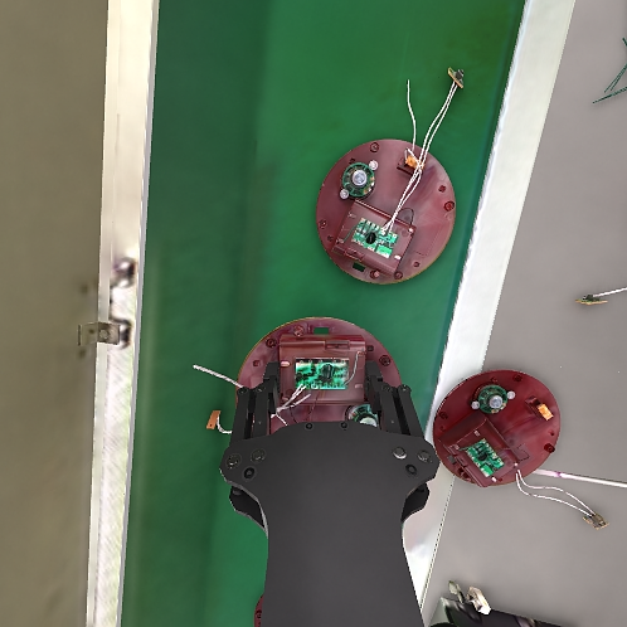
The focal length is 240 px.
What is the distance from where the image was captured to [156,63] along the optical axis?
0.21 m

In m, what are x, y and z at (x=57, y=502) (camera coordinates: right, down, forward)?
(-0.244, 0.180, 0.230)

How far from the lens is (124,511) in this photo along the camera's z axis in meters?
0.26

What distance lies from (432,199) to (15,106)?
1.018 feet

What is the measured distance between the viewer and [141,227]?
0.23 metres

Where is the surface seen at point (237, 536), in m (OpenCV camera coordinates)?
(-0.086, 0.251, 0.274)

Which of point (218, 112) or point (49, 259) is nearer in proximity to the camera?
point (49, 259)

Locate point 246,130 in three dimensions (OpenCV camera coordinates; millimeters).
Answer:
(-61, -166, 218)

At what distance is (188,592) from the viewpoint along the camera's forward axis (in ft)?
0.93

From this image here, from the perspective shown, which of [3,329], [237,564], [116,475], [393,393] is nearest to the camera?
[393,393]

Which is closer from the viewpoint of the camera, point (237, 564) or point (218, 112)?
point (218, 112)

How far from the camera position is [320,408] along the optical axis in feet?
0.60

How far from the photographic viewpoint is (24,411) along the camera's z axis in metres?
0.19

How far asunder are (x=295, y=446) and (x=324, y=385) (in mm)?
59

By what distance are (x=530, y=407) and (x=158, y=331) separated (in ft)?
1.23

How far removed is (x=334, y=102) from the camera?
214mm

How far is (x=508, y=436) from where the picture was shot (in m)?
0.24

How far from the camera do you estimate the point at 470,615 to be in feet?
0.88

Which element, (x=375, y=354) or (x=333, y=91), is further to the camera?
(x=333, y=91)

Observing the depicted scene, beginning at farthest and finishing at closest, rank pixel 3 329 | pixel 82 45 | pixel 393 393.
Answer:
1. pixel 82 45
2. pixel 3 329
3. pixel 393 393

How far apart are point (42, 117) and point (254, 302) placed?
0.20 meters

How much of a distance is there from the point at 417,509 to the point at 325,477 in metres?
0.04

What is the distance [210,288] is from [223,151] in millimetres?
127
